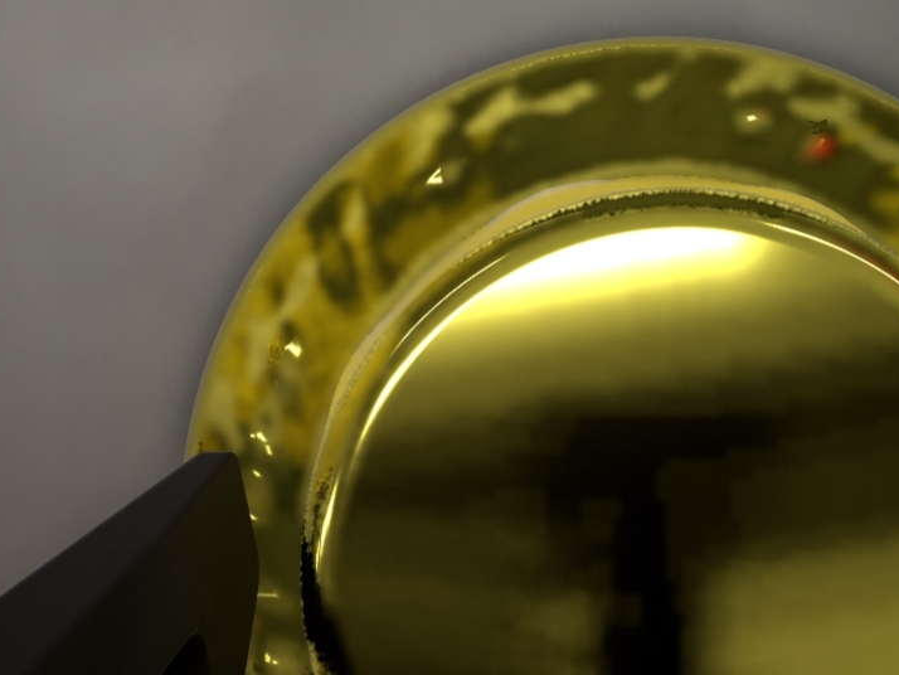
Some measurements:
The fingertips would draw level with pixel [248, 489] after a forward move of 2cm.
The distance from the fingertips to pixel [370, 178] is 5cm.
Relative to the jaws, the side-to-side position of pixel [248, 489] is 4cm left.
